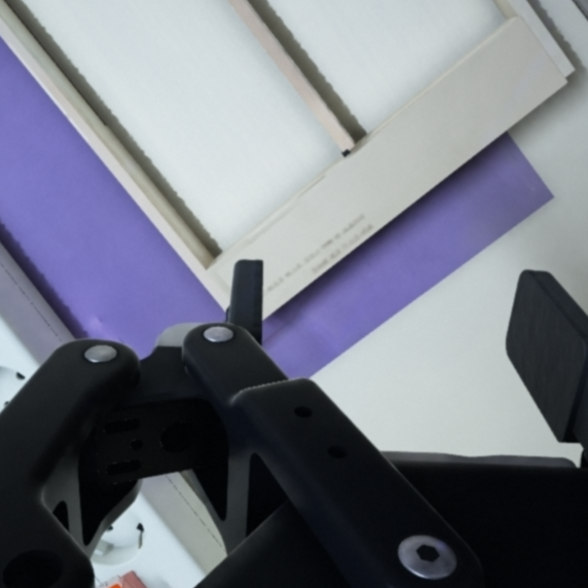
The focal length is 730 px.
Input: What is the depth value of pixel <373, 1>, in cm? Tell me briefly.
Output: Pixel <373, 1> appears at a camera distance of 32 cm.
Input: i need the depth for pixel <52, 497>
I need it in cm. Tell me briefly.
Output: Measured from the camera, pixel <52, 497> is 9 cm away.
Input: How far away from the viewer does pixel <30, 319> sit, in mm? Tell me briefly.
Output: Relative to the camera, pixel <30, 319> sits at a depth of 356 mm.
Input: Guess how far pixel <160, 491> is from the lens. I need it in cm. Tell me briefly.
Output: The distance between the lens and pixel <160, 491> is 38 cm.
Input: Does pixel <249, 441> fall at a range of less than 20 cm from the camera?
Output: Yes.
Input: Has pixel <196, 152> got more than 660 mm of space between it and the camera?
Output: No.
